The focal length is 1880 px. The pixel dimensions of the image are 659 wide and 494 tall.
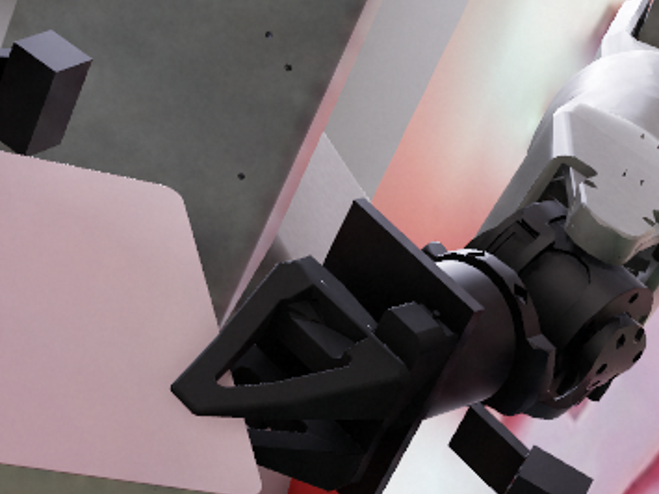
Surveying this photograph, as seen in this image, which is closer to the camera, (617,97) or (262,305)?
(262,305)

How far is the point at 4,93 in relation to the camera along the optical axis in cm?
75.1

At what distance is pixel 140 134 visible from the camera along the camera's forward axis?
1.105 metres

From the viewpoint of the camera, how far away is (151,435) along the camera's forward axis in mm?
599

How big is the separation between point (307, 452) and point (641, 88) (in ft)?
1.249

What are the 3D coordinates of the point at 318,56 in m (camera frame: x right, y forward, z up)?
(-0.006, 1.056, 0.106)

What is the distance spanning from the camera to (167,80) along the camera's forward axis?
108.5 cm

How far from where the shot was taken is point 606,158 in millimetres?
829

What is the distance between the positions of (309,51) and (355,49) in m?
0.102

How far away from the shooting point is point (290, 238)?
4.499ft

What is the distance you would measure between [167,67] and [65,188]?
395 millimetres

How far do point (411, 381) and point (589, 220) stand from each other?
138mm

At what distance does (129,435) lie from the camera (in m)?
0.594

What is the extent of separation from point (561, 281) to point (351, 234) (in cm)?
11.3

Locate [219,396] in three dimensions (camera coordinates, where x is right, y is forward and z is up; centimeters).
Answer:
(-3.6, 62.2, -5.0)

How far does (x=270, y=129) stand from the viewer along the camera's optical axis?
1.083 metres

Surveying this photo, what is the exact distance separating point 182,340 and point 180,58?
453mm

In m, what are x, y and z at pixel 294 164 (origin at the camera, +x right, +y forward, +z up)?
(-0.021, 1.103, 0.048)

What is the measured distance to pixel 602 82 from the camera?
97.3cm
